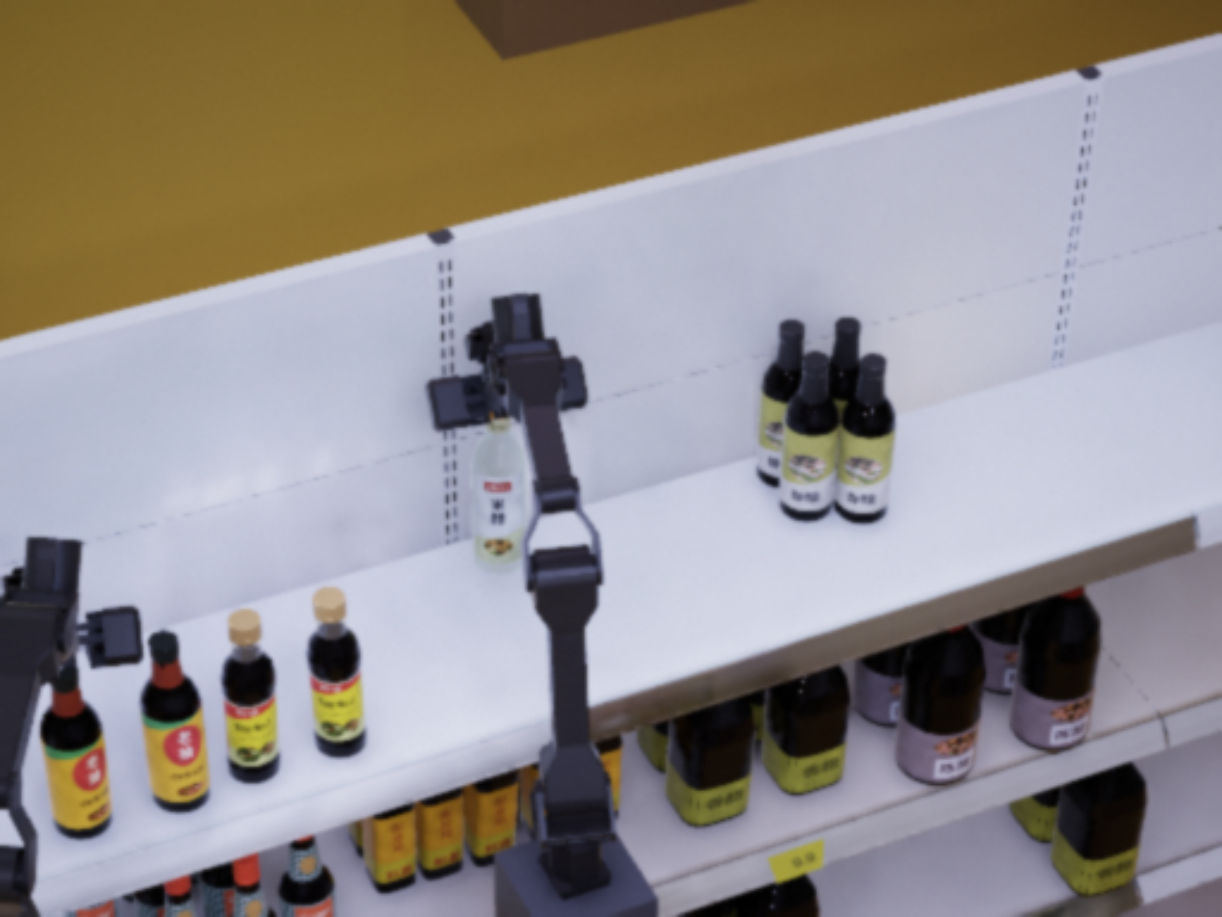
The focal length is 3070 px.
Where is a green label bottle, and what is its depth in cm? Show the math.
Location: (812, 426)
Endpoints: (782, 435), (837, 438)
Size in pixels = √((837 − 782)² + (438 − 435)²) = 55 px
Real size ≈ 6.8 cm
Depth = focal length × real size / size in pixels = 3070 × 6.8 / 55 = 379.6 cm
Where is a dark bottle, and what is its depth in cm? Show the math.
Location: (1111, 820)
Endpoints: (1055, 821), (1140, 834)
Size in pixels = √((1140 − 1055)² + (834 − 821)²) = 86 px
Real size ≈ 11.9 cm
Depth = focal length × real size / size in pixels = 3070 × 11.9 / 86 = 424.8 cm
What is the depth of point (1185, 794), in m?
4.516
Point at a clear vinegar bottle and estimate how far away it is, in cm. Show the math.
Location: (502, 540)
Endpoints: (472, 496), (527, 496)
Size in pixels = 527 − 472 = 55 px
Real size ≈ 6.7 cm
Depth = focal length × real size / size in pixels = 3070 × 6.7 / 55 = 374.0 cm
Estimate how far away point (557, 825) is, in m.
3.418
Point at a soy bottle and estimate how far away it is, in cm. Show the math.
Location: (332, 724)
Endpoints: (310, 690), (362, 686)
Size in pixels = √((362 − 310)² + (690 − 686)²) = 52 px
Real size ≈ 6.0 cm
Depth = focal length × real size / size in pixels = 3070 × 6.0 / 52 = 354.2 cm
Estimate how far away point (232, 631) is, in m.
3.427
